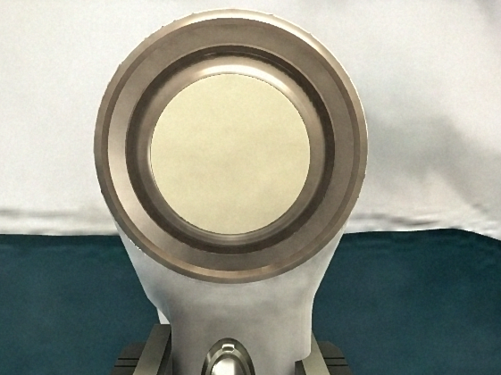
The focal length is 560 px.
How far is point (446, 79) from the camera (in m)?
0.250
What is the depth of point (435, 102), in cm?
25.1
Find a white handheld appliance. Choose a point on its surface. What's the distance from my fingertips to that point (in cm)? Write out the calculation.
Where the fingertips would meet: pixel (231, 367), depth ≈ 14.8 cm
White handheld appliance: pixel (190, 190), depth ≈ 10.2 cm
Ahead = object depth - fingertip depth = 10.2 - 14.8 = -4.6 cm
Right of the fingertips ≈ -0.7 cm
Down from the fingertips ≈ -4.5 cm
Distance = √(ahead² + right² + down²) = √((-4.6)² + (-0.7)² + (-4.5)²) = 6.5 cm
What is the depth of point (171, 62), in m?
0.108
